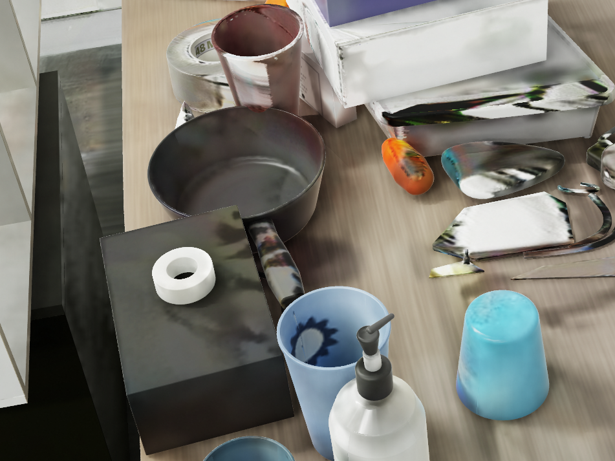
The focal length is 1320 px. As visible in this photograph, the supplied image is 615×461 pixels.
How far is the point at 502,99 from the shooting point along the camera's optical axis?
128.3 centimetres

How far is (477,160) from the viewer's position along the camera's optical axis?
4.207ft

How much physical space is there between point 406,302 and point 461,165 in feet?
0.561

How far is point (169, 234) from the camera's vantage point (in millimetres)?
1174

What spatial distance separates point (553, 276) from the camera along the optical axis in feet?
3.898

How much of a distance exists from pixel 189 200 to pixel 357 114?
0.211m

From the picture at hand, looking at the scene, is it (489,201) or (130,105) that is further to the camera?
(130,105)

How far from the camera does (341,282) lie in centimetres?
121.7

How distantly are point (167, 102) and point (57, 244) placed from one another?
313mm

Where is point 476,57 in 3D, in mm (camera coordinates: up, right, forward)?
(170, 166, 1293)

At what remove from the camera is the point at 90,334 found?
70.79 inches

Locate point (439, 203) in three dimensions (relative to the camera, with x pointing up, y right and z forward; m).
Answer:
(0.026, 0.128, 1.282)

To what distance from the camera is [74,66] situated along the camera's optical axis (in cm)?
280.2

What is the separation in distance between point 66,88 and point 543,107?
5.430 ft

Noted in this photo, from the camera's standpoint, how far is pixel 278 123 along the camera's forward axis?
132.6 centimetres

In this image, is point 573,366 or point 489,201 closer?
point 573,366

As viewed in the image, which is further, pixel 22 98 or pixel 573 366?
pixel 22 98
